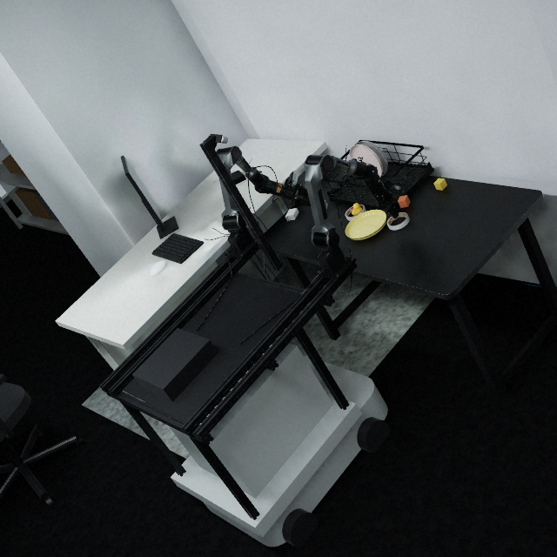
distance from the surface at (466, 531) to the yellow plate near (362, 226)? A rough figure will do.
1.3 meters.
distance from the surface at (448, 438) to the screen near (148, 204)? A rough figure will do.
1.7 meters.
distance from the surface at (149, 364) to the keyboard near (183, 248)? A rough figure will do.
0.8 meters.
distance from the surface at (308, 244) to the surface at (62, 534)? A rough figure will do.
1.8 meters.
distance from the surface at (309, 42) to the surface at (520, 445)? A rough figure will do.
1.9 meters.
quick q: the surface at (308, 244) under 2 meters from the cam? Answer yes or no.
No.
